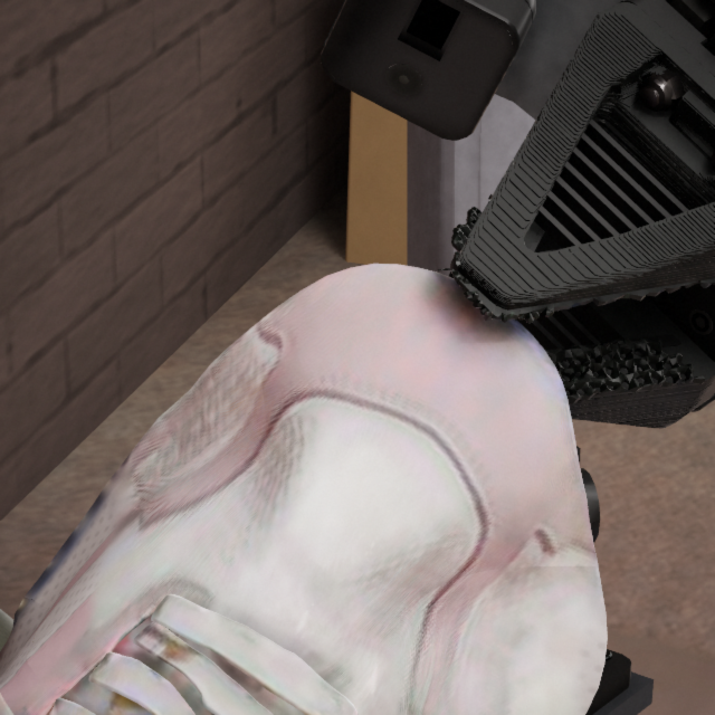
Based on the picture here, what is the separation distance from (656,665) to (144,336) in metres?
0.71

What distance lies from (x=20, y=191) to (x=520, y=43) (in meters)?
1.53

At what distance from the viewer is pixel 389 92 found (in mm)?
602

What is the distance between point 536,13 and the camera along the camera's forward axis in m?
0.60

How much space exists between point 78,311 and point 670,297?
66.38 inches

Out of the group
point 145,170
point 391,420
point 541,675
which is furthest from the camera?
point 145,170

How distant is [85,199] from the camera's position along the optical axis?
2221 mm

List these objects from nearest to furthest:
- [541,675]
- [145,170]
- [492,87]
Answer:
1. [541,675]
2. [492,87]
3. [145,170]

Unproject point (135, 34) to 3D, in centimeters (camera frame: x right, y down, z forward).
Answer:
(-20.6, -30.0, 230.7)

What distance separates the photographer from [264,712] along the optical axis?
0.50 m

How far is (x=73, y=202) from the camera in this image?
2.19m

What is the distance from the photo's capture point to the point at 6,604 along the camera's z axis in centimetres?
195.4

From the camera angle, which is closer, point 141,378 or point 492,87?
point 492,87

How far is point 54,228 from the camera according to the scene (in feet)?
7.07

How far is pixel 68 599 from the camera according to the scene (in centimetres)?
53.4

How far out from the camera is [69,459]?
2.23 m

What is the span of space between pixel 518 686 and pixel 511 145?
1.329ft

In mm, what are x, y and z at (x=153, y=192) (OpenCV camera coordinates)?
(-196, -159, 2395)

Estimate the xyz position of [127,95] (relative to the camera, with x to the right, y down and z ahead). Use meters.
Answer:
(-0.213, -0.243, 2.302)

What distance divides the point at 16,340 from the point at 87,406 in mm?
192

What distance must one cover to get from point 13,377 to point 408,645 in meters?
1.60

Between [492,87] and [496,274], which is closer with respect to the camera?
[496,274]

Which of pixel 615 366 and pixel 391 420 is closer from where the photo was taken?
pixel 391 420
